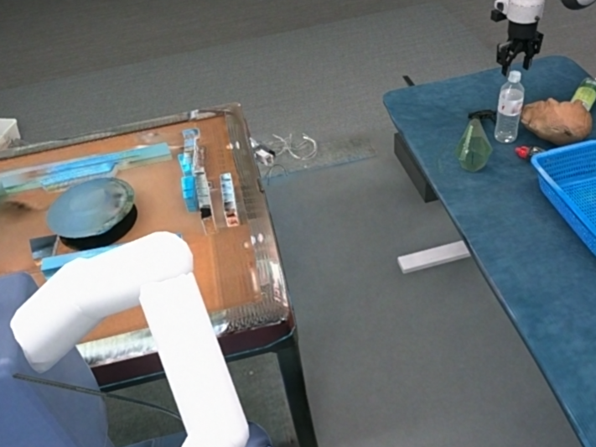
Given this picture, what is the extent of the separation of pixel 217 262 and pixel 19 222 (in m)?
0.653

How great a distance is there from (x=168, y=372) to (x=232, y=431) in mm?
116

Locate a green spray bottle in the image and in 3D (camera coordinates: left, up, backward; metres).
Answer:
(476,153), at (-0.504, 0.200, -1.636)

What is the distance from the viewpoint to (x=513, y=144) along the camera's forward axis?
1754 mm

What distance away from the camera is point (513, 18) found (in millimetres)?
1483

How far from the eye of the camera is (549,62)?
2.059 metres

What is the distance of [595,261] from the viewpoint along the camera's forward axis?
4.623 feet

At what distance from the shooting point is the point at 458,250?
2396 millimetres

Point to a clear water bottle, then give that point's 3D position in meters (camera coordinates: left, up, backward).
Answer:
(508,117), at (-0.618, 0.311, -1.693)

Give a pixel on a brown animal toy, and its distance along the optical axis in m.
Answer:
(544,118), 1.669 m

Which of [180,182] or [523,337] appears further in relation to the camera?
[180,182]

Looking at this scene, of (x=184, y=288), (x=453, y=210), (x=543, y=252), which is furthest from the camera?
(x=453, y=210)

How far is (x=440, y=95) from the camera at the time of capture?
1985 millimetres

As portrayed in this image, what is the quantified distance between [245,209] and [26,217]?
0.663m

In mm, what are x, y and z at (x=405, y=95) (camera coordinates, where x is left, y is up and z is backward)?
(-373, 447, -2008)

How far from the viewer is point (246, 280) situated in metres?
1.487

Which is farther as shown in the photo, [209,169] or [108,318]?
[209,169]

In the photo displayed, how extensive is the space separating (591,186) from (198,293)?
1.220m

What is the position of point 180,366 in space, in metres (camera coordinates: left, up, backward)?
(0.156, -0.188, -0.792)

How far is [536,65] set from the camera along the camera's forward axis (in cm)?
205.3
